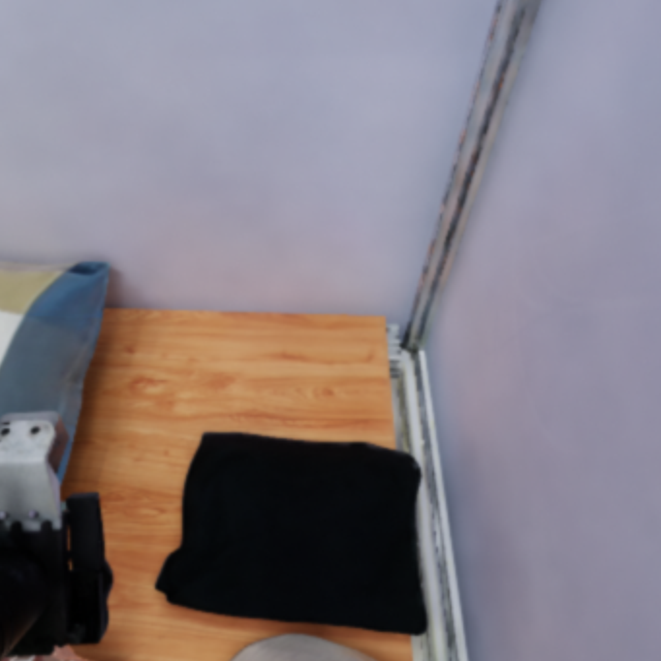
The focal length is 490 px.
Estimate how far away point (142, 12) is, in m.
0.475
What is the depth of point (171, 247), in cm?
70.9
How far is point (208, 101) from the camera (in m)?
0.538
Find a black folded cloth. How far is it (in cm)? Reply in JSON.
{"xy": [262, 504], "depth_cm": 59.5}
